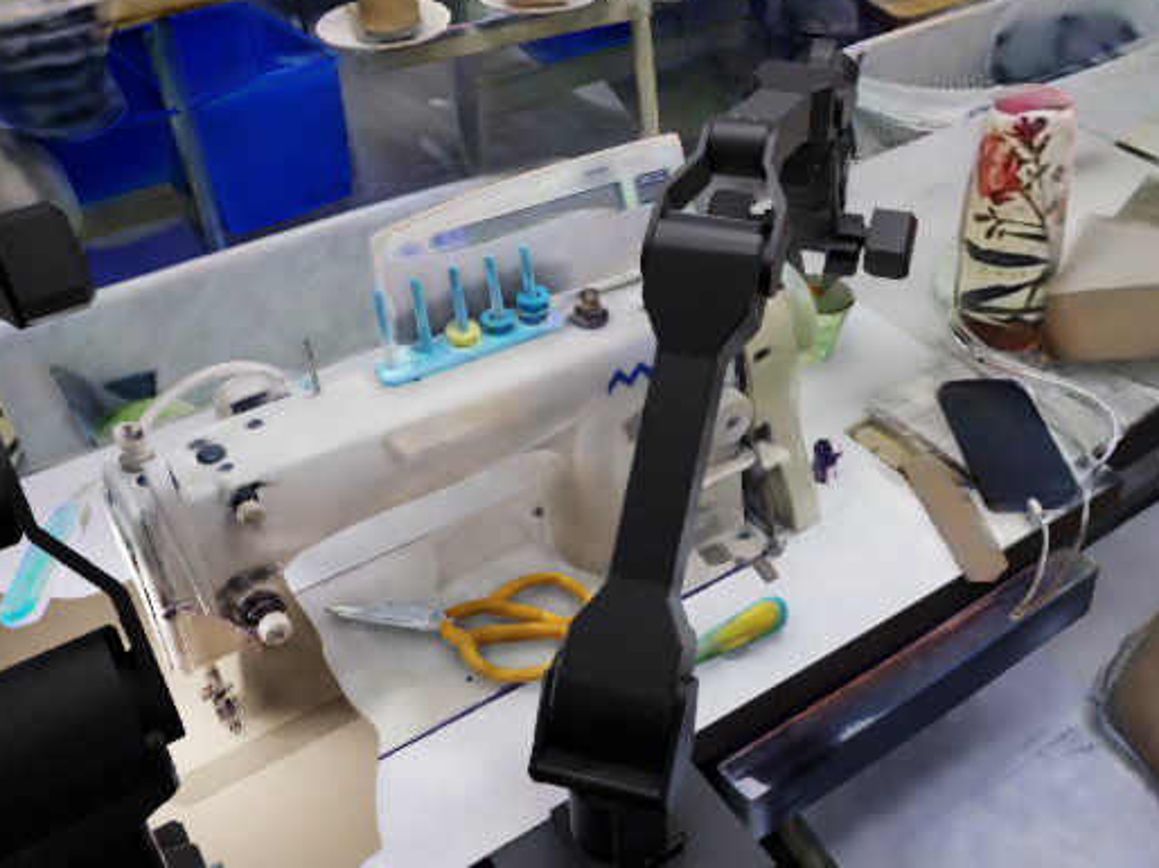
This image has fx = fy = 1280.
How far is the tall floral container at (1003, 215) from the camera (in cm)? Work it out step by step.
Physical size ≈ 9.4 cm
Endpoints: (960, 210), (1066, 223)
Size in the image = √((1066 − 960)² + (223 − 210)²) = 107 px
Distance = focal length × physical size / size in the image = 1280 × 9.4 / 107 = 112.4 cm
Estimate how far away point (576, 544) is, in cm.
96.7
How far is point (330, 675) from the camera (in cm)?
89.9
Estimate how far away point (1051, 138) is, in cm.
108.2
